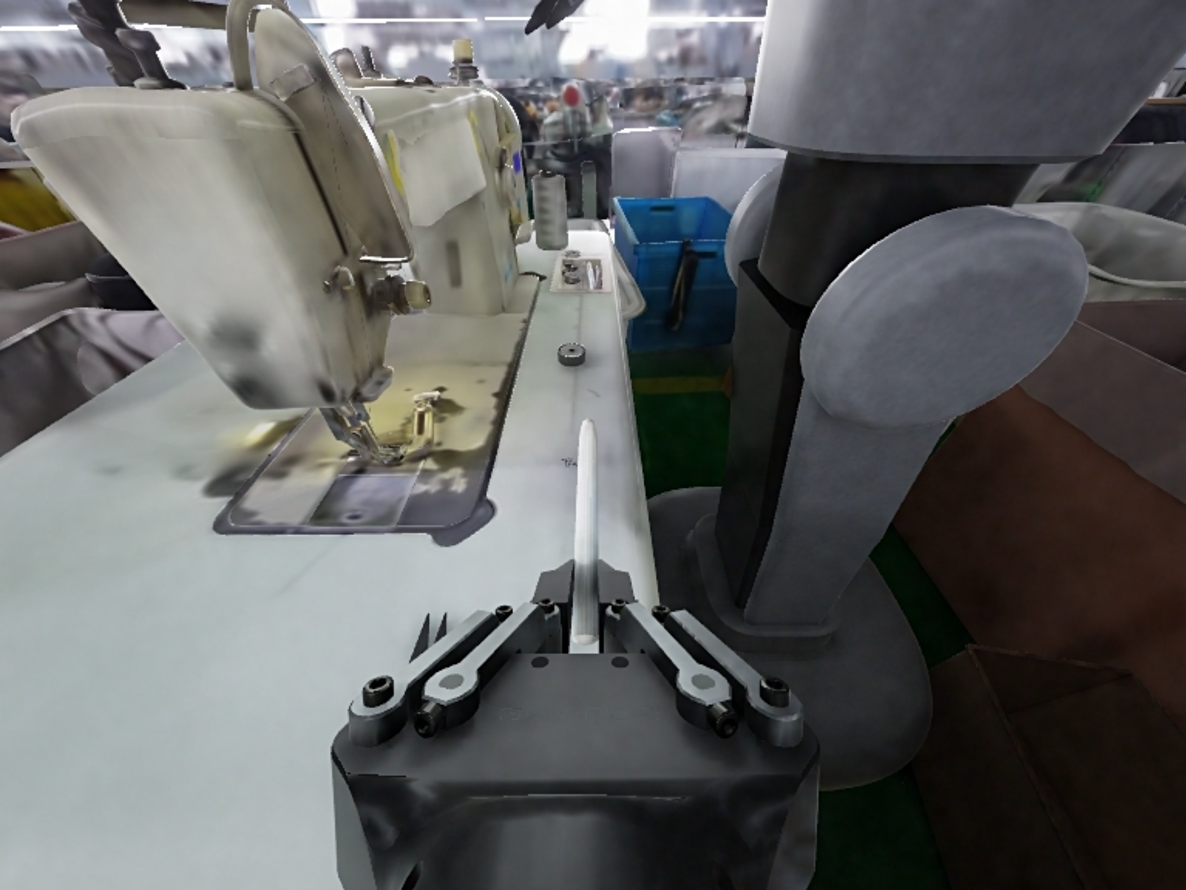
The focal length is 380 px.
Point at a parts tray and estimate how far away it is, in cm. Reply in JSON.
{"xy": [582, 258], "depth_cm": 66.3}
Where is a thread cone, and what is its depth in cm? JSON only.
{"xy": [555, 201], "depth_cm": 64.4}
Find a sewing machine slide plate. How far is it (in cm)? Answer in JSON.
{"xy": [388, 502], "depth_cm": 27.8}
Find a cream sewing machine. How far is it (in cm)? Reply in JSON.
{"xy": [414, 159], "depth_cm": 26.8}
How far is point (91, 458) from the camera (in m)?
0.309
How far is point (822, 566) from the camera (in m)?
0.469
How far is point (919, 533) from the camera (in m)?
1.036
